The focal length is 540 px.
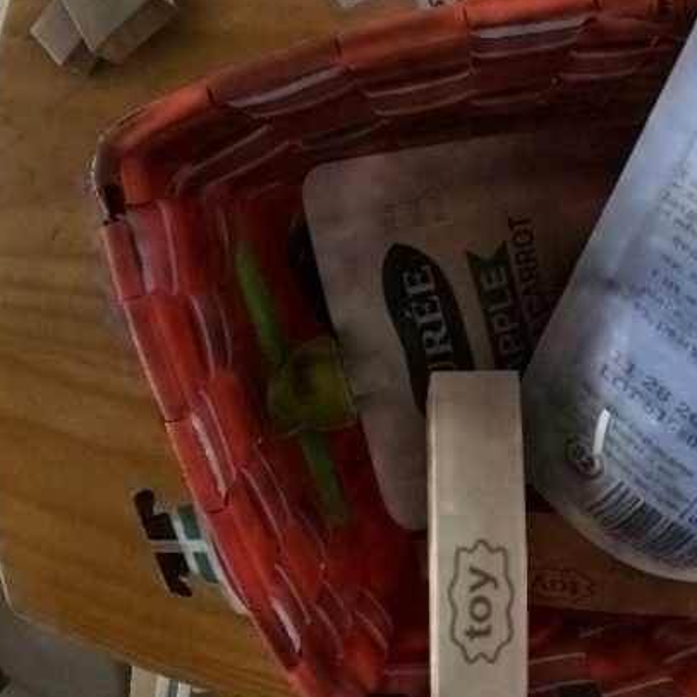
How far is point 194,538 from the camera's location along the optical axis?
7.30 inches

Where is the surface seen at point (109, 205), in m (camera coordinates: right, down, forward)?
(-0.035, -0.020, 0.071)

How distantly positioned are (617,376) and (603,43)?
0.055m

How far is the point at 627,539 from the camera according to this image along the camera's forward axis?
0.084m

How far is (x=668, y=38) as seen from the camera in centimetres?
6.5

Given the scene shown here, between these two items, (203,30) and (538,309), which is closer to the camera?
(538,309)

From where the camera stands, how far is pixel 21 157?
16.6 cm

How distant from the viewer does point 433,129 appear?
0.346 feet

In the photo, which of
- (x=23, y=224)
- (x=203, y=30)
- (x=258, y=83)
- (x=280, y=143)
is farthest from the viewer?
(x=23, y=224)

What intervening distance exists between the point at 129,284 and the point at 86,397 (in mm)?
129

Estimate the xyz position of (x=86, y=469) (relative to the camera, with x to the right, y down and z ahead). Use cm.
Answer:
(-10.2, 4.5, 18.8)

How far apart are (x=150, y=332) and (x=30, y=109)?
5.96 inches

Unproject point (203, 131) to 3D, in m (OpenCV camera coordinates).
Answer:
(-0.023, -0.033, 0.076)

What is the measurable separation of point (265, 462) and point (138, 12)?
0.399ft

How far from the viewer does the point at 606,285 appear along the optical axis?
8.0 cm

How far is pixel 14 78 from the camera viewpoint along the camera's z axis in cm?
16.0

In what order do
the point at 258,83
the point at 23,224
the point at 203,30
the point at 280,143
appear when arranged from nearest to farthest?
the point at 258,83 → the point at 280,143 → the point at 203,30 → the point at 23,224

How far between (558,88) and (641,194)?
3.1 centimetres

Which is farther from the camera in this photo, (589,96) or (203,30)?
(203,30)

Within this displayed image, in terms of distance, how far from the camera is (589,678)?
0.096m

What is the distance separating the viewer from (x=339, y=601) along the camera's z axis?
11.0 cm

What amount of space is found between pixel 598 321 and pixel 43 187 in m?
0.181

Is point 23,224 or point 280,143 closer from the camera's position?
point 280,143
